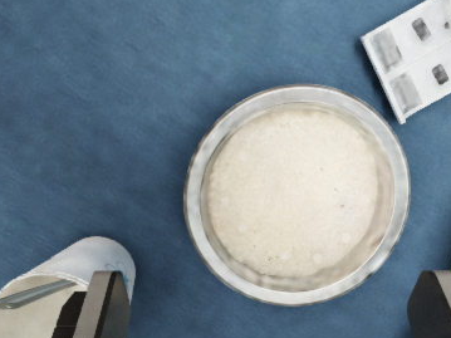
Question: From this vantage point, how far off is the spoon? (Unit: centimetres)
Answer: ~17.0 cm

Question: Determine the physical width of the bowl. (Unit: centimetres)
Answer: ~13.6 cm

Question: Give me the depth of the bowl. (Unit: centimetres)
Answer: ~26.1 cm

